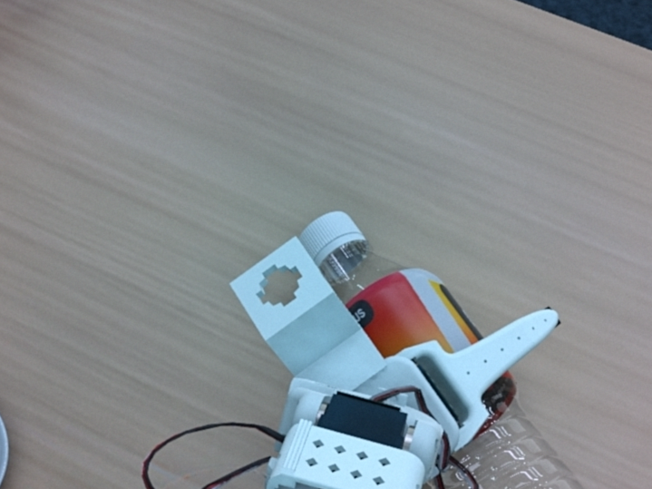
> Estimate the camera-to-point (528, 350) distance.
around 68.3 centimeters
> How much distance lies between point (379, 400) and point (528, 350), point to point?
around 10.0 centimeters
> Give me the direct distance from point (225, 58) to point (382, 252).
around 16.1 centimeters
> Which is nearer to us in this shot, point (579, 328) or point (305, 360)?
point (305, 360)
